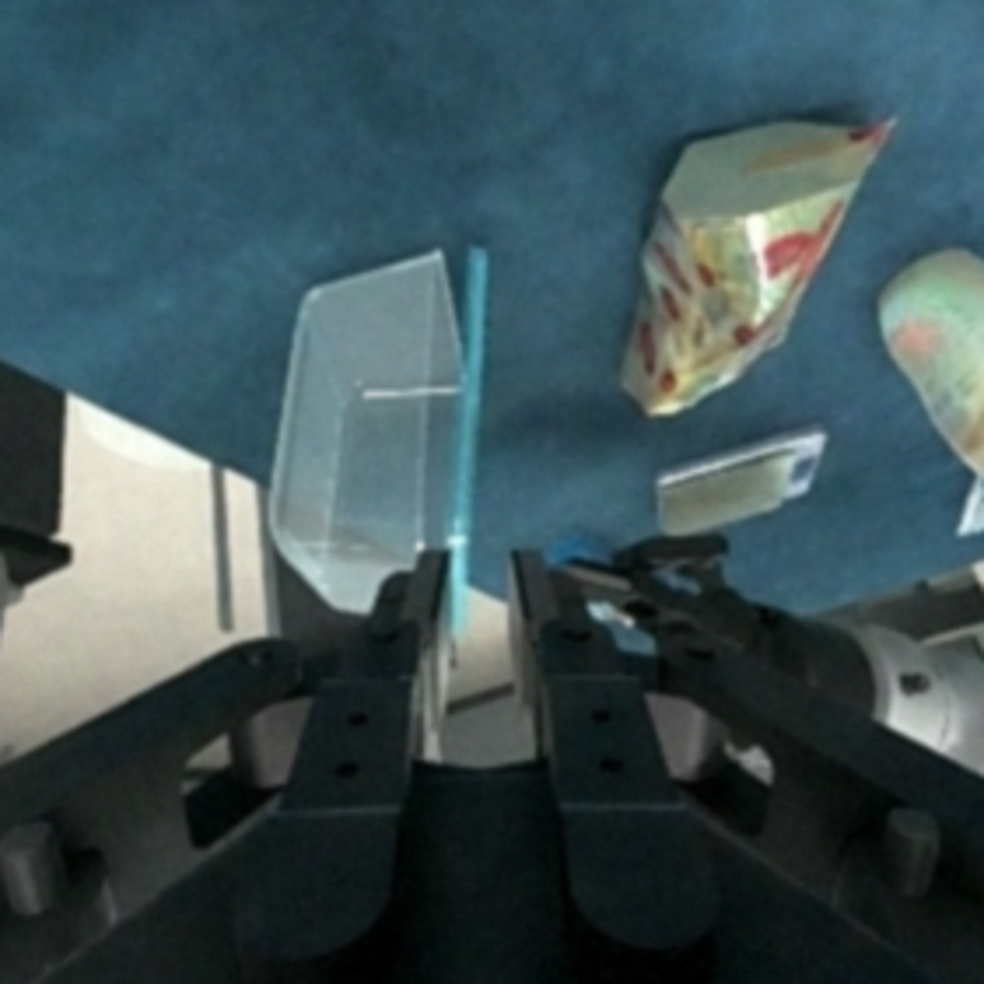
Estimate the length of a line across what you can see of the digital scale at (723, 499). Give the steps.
Physical size ≈ 12.3 cm
Edges: (658, 506), (819, 458)
Size in pixels = sqrt((819 - 658)^2 + (506 - 458)^2) = 168 px
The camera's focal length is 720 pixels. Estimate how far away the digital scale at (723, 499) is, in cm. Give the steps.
Depth = focal length * physical size / size in pixels = 720 * 12.3 / 168 = 52.7 cm
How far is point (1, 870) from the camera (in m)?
0.073
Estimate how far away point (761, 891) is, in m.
0.068
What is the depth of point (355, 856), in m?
0.061
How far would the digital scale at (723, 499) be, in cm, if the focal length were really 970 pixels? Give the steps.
Depth = focal length * physical size / size in pixels = 970 * 12.3 / 168 = 71.0 cm
